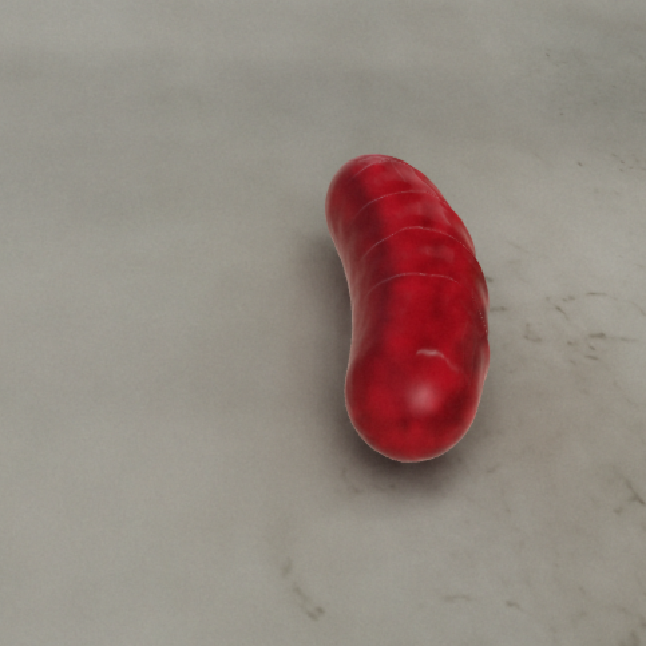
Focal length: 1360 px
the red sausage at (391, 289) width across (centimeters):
2.9
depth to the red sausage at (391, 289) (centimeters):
27.0
